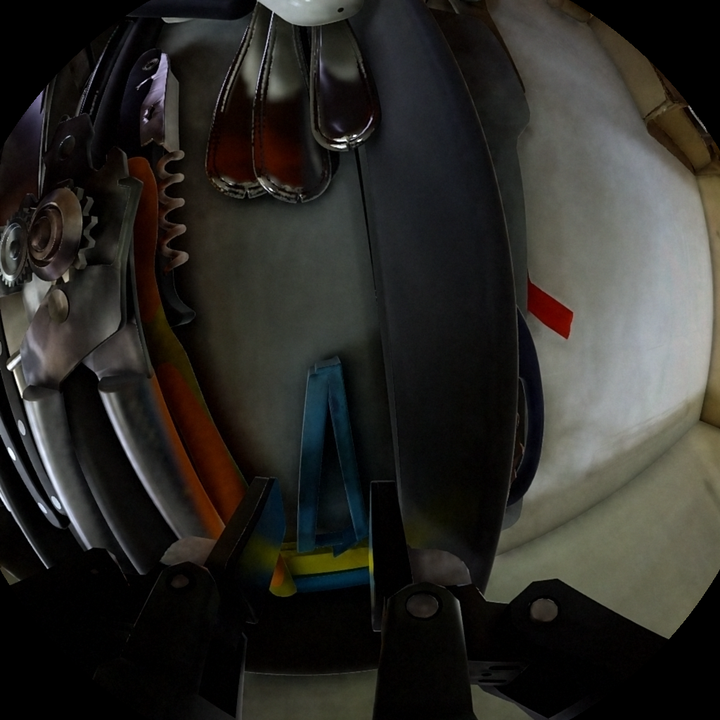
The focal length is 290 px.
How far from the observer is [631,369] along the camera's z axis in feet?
0.407

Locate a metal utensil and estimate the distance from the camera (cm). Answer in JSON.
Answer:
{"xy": [285, 138], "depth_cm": 6.6}

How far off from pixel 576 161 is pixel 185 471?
8.64 inches

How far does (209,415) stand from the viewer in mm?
78

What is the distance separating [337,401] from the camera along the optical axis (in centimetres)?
8.0

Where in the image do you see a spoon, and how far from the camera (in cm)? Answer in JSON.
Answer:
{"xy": [230, 124], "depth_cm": 5.9}

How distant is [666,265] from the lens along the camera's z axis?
117mm

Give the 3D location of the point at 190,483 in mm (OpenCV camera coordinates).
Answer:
(-51, 37, 71)

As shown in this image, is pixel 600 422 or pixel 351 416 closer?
pixel 351 416

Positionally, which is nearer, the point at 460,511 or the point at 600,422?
the point at 460,511

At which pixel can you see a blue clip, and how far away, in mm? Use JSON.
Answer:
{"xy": [326, 380], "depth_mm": 78}

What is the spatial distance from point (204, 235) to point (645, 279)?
0.779 ft

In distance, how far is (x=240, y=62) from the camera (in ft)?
0.173

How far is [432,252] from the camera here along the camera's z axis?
58 millimetres

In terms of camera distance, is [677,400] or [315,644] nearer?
[315,644]

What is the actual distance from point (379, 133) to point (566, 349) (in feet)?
0.395

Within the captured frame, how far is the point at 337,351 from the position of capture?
8.8cm

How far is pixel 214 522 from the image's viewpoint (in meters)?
0.078

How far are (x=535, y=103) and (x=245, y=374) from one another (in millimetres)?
191

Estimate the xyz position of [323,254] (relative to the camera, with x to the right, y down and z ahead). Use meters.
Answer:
(-0.011, -0.032, 0.082)

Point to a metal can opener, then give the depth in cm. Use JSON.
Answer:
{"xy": [65, 287], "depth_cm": 4.3}
